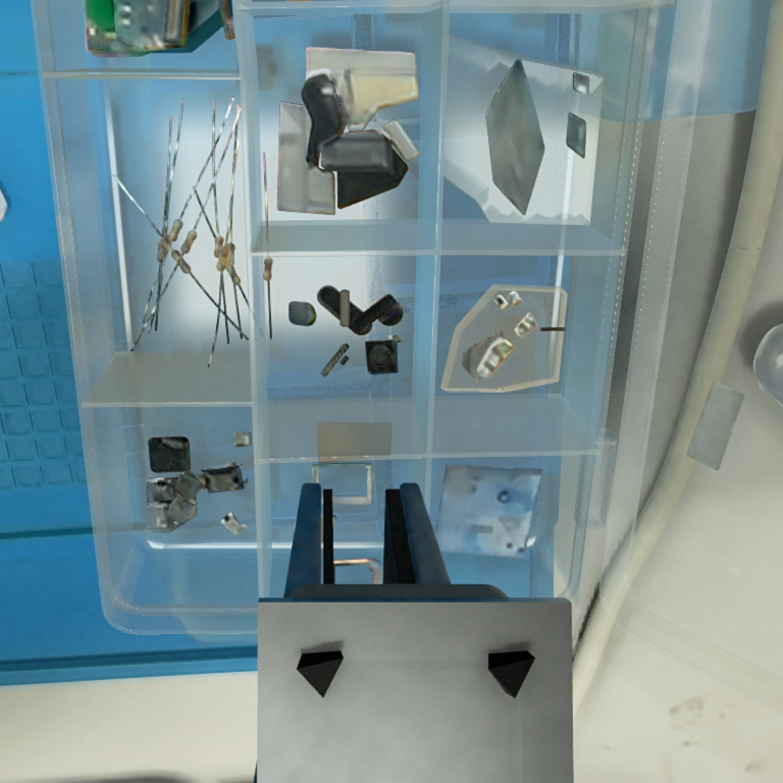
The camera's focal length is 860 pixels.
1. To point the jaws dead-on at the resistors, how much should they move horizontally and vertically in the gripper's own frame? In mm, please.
That's 28 millimeters to the left and 62 millimeters up.
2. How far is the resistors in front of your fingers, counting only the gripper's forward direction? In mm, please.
About 19 millimeters along the axis.
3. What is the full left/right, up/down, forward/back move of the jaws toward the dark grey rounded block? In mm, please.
4 millimeters to the right, 77 millimeters up and 31 millimeters forward in the gripper frame.
